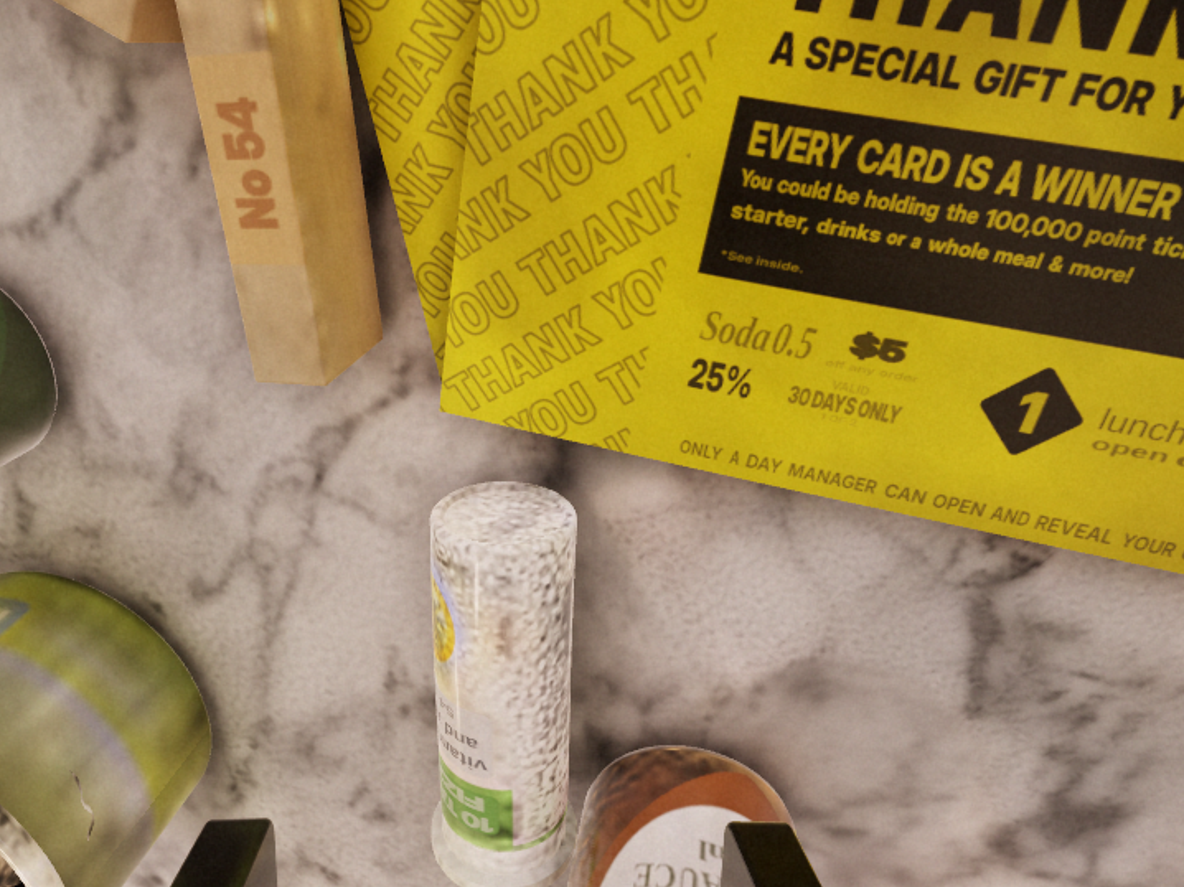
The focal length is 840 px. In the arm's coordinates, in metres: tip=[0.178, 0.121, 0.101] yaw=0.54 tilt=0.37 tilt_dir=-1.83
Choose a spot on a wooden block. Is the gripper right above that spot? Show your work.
Wooden block: at (305, 271)
Where the gripper would land: (608, 507)
Offset right in the image ≈ -0.049 m
Offset up in the image ≈ 0.052 m
Image right, in the arm's axes = (cos(yaw), sin(yaw)) = (cos(0.54), sin(0.54)) = (0.858, 0.514)
Image up, in the arm's axes = (-sin(yaw), cos(yaw)) = (-0.514, 0.858)
Move = offset right × image right + offset up × image up = -0.049 × (0.858, 0.514) + 0.052 × (-0.514, 0.858) = (-0.069, 0.019) m
Target = tip + move = (0.178, 0.121) + (-0.069, 0.019) = (0.109, 0.140) m
Distance to move = √((-0.069)² + 0.019²) = 0.072 m
Lined up (within 0.02 m)? 0.072 ≥ 0.02, so no
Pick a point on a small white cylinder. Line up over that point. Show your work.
Small white cylinder: at (480, 719)
Where the gripper would land: (608, 507)
Offset right in the image ≈ -0.018 m
Offset up in the image ≈ -0.034 m
Image right, in the arm's axes = (cos(yaw), sin(yaw)) = (cos(0.54), sin(0.54)) = (0.858, 0.514)
Image up, in the arm's axes = (-sin(yaw), cos(yaw)) = (-0.514, 0.858)
Move = offset right × image right + offset up × image up = -0.018 × (0.858, 0.514) + (-0.034) × (-0.514, 0.858) = (0.002, -0.038) m
Target = tip + move = (0.178, 0.121) + (0.002, -0.038) = (0.180, 0.083) m
Distance to move = √(0.002² + (-0.038)²) = 0.038 m
Lined up before moving (within 0.02 m)? 0.038 ≥ 0.02, so no
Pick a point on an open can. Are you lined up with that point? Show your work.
Open can: at (81, 754)
Where the gripper would land: (608, 507)
Offset right in the image ≈ -0.112 m
Offset up in the image ≈ -0.062 m
Image right, in the arm's axes = (cos(yaw), sin(yaw)) = (cos(0.54), sin(0.54)) = (0.858, 0.514)
Image up, in the arm's axes = (-sin(yaw), cos(yaw)) = (-0.514, 0.858)
Move = offset right × image right + offset up × image up = -0.112 × (0.858, 0.514) + (-0.062) × (-0.514, 0.858) = (-0.064, -0.111) m
Target = tip + move = (0.178, 0.121) + (-0.064, -0.111) = (0.114, 0.010) m
Distance to move = √((-0.064)² + (-0.111)²) = 0.128 m
Lined up (within 0.02 m)? 0.128 ≥ 0.02, so no
